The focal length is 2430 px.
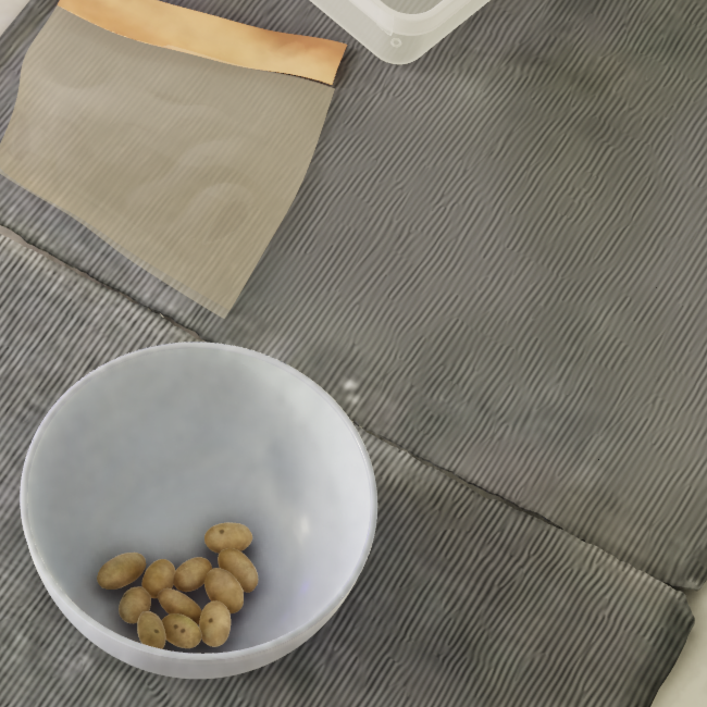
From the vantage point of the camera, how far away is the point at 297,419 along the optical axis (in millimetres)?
1070

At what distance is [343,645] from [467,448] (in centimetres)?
11.7

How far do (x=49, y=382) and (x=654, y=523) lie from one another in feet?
0.939

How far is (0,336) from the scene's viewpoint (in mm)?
1132

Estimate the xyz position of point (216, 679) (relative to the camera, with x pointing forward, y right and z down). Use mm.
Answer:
(1054, -59, 142)

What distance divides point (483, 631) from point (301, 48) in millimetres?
328

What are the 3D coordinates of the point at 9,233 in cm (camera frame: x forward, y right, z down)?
(116.5, -16.5, -5.8)

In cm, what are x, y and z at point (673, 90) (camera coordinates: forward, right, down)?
(124.7, 16.4, -13.4)

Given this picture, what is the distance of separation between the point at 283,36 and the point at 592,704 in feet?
1.260

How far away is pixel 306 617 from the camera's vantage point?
104.7 cm

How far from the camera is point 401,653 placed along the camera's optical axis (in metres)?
1.069

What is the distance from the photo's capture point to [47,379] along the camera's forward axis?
1.123 metres

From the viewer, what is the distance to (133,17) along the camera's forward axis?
122.9 cm

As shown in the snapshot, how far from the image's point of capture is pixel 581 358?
1158 mm

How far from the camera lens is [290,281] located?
1.164 meters

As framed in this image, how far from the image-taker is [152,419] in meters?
1.080
